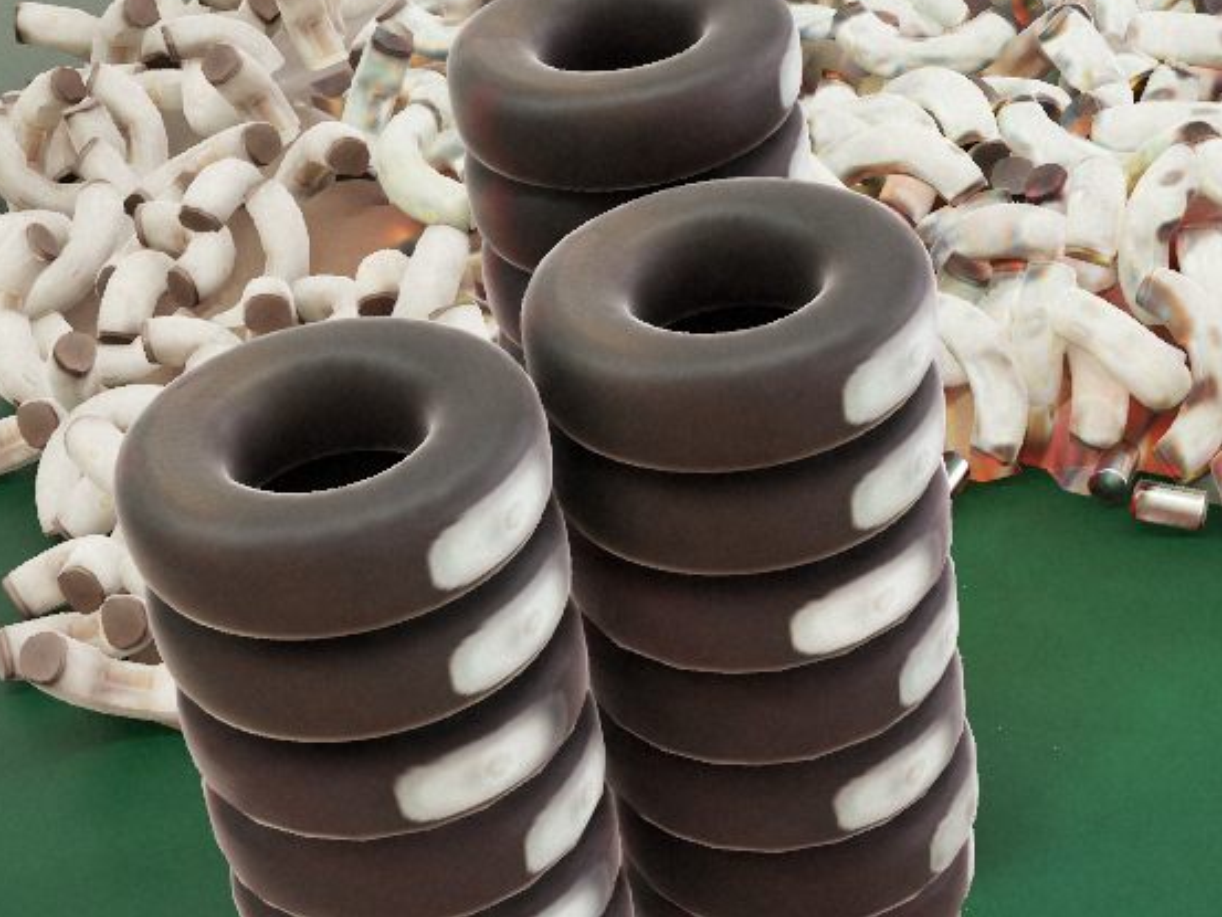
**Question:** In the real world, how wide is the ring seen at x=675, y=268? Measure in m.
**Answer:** approximately 0.067 m

